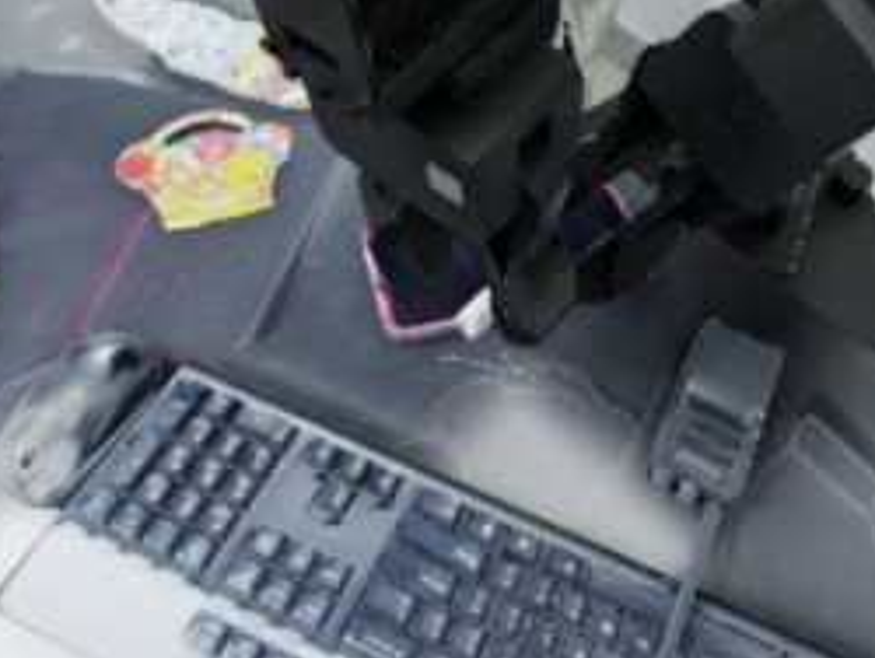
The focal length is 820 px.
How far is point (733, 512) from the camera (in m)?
0.486
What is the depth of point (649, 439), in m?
0.503
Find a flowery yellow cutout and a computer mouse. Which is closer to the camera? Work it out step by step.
Flowery yellow cutout: at (169, 180), depth ≈ 56.0 cm
Computer mouse: at (75, 386), depth ≈ 45.9 cm
Depths: 45.9 < 56.0
Answer: computer mouse
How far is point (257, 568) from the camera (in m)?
0.415
